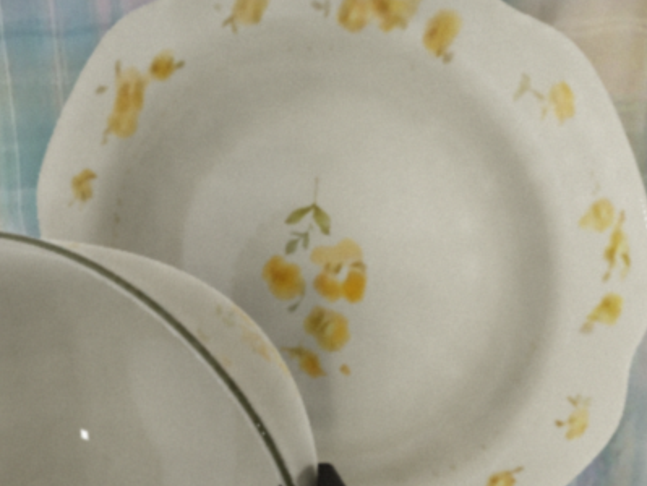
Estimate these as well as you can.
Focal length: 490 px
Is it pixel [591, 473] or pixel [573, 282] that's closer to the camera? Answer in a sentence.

That would be pixel [573, 282].

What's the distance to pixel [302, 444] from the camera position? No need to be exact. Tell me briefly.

Approximately 0.10 metres.

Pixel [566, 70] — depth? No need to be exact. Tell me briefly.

About 0.14 metres.

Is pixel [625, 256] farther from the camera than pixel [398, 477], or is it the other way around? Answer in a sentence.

That would be pixel [398, 477].

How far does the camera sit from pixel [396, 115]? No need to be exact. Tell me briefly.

Maybe 0.18 metres.

